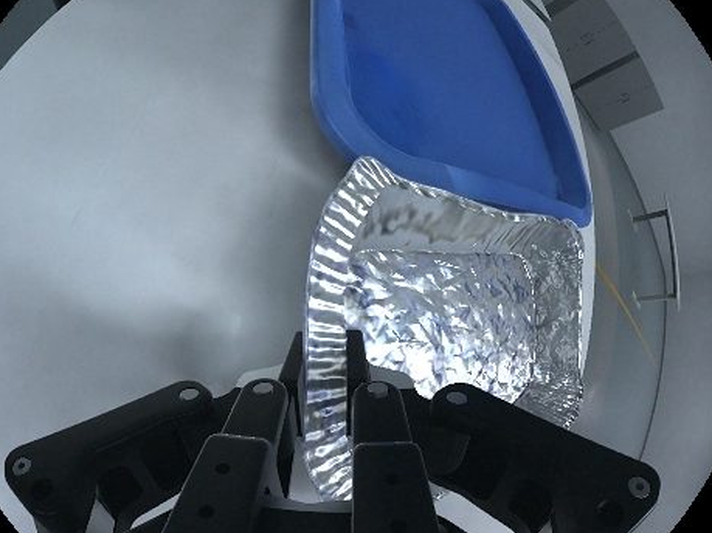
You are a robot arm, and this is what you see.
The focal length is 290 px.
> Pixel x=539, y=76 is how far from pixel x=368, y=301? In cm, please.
33.6 cm
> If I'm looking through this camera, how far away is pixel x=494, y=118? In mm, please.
Around 211 mm.
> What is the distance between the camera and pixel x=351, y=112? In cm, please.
Its depth is about 11.1 cm.
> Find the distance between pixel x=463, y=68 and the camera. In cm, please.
Maybe 20.6 cm.
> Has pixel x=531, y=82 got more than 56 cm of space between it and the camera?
no
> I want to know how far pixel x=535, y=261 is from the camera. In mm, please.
Maybe 193 mm.
